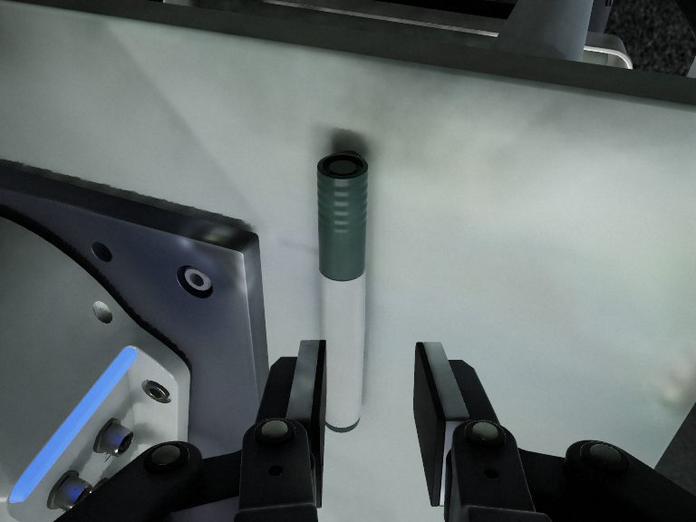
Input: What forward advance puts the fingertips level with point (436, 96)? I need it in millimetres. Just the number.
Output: 46
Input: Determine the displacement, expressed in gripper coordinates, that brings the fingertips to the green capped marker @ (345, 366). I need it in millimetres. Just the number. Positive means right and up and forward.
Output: -7, -40, 73
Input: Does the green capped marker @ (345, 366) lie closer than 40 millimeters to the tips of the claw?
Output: no
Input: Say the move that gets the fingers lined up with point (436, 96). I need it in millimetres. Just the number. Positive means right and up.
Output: 20, 68
